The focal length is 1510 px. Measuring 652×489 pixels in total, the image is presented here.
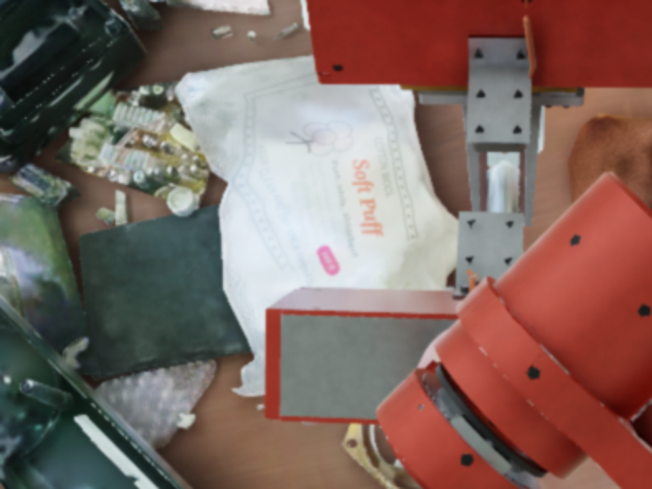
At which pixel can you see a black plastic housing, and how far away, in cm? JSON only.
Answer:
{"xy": [81, 448], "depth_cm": 86.6}

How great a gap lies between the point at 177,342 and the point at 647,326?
1.721ft

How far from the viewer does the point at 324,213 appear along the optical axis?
2.819 feet

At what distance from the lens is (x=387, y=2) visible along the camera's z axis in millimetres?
630

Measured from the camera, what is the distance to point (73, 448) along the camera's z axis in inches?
34.13

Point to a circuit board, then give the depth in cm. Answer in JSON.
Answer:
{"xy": [147, 149], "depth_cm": 92.7}

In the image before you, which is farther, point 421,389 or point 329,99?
point 329,99

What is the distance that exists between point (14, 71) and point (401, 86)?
1.183 feet

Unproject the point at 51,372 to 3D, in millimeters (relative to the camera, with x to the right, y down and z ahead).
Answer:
(-158, 74, 881)

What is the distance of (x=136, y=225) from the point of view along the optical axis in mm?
911

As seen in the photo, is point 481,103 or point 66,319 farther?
point 66,319

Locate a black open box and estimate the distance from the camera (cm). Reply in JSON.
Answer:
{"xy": [7, 73], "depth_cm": 95.0}

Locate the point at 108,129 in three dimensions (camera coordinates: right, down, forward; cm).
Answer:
(-13.2, -6.9, 92.1)

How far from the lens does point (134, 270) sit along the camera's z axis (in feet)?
2.960

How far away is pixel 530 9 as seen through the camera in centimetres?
62.4

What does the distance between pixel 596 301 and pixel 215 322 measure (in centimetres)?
51.4

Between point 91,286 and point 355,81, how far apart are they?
0.296 metres

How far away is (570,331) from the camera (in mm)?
393

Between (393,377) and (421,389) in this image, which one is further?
(393,377)

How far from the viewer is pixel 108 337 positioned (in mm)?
892
